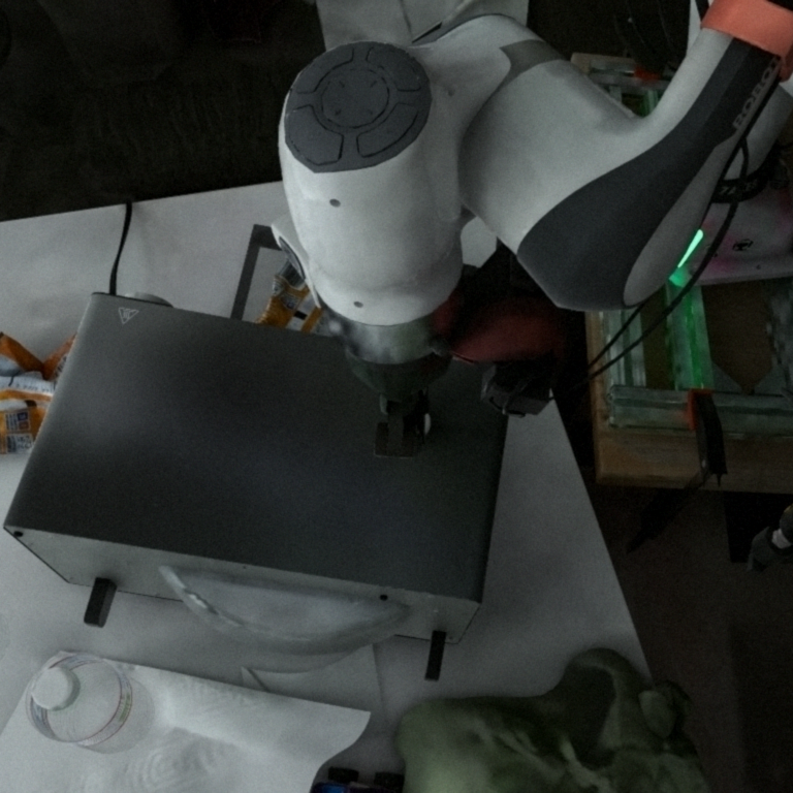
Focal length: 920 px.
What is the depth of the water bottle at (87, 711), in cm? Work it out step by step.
Physical span ≈ 6.9 cm
Edges: (78, 746), (103, 658)
Span in pixels = √((103 − 78)² + (746 − 658)²) = 91 px
Distance = focal length × physical span ÷ span in pixels = 920 × 6.9 ÷ 91 = 69.8 cm
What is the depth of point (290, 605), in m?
0.728
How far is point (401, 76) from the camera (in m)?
0.416
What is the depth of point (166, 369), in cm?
73.5
